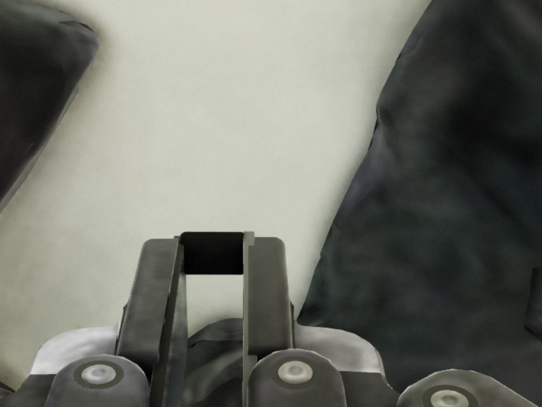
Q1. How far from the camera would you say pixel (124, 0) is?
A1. 33.8 centimeters

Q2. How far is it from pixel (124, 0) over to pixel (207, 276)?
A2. 12.8 centimeters

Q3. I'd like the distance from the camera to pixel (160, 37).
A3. 34.3 centimeters

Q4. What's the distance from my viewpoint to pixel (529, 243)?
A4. 31.4 centimeters

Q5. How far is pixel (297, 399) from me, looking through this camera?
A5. 10.6 centimeters

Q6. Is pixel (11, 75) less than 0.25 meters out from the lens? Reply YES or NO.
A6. NO

